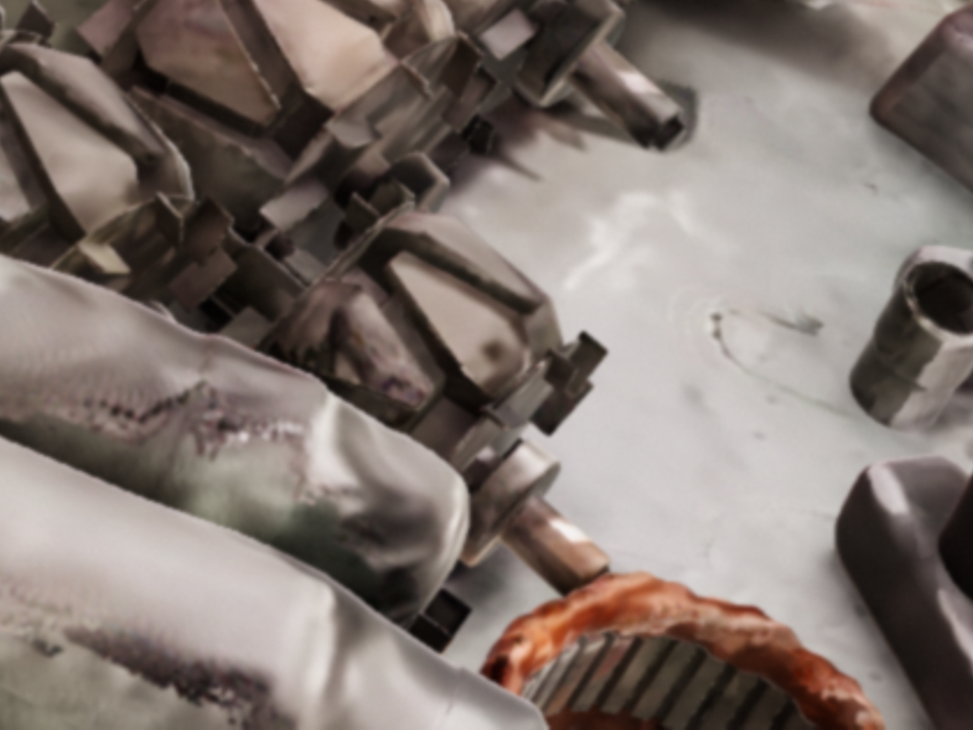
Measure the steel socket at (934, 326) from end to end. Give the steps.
Actual span ~ 4.8 cm
Opposite edges: (875, 421), (968, 273)
Apparent span = sqrt((968 - 875)**2 + (421 - 273)**2) = 175 px
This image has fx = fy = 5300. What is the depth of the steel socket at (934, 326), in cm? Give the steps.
Distance = focal length * actual span / apparent span = 5300 * 4.8 / 175 = 145.4 cm
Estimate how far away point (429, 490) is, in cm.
114.6
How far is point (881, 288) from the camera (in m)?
1.50
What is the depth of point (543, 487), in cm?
131.1
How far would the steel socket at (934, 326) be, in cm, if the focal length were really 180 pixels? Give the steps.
Distance = focal length * actual span / apparent span = 180 * 4.8 / 175 = 4.9 cm
